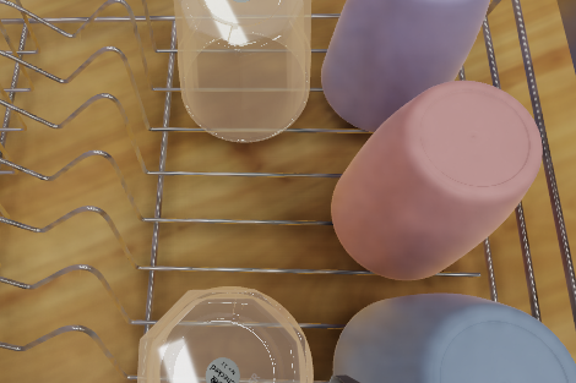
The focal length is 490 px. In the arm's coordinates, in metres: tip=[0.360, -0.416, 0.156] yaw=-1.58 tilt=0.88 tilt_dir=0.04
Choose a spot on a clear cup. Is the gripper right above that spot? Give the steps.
Clear cup: pixel (238, 12)
Spot straight below the gripper: (197, 363)
Error right in the picture ≈ 0.016 m
Error up in the picture ≈ 0.159 m
Picture right, in the arm's axes = (cos(yaw), sin(yaw)) = (cos(-1.58), sin(-1.58)) = (-0.009, -1.000)
Picture up, in the arm's axes = (-sin(yaw), cos(yaw)) = (1.000, -0.009)
Move = error right × picture right + error up × picture up = 0.016 × (-0.009, -1.000) + 0.159 × (1.000, -0.009) = (0.159, -0.017) m
Goal = tip + move = (0.360, -0.416) + (0.159, -0.017) = (0.519, -0.433) m
Length of the move = √(0.159² + (-0.017)²) = 0.160 m
Lined up (within 0.02 m)? 0.160 ≥ 0.02, so no
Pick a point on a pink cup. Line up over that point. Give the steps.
Pink cup: pixel (412, 215)
Spot straight below the gripper: (197, 363)
Error right in the picture ≈ 0.087 m
Error up in the picture ≈ 0.058 m
Picture right, in the arm's axes = (cos(yaw), sin(yaw)) = (cos(-1.58), sin(-1.58)) = (-0.009, -1.000)
Picture up, in the arm's axes = (-sin(yaw), cos(yaw)) = (1.000, -0.009)
Move = error right × picture right + error up × picture up = 0.087 × (-0.009, -1.000) + 0.058 × (1.000, -0.009) = (0.057, -0.088) m
Goal = tip + move = (0.360, -0.416) + (0.057, -0.088) = (0.417, -0.504) m
Length of the move = √(0.057² + (-0.088)²) = 0.105 m
Lined up before moving (within 0.02 m)? 0.105 ≥ 0.02, so no
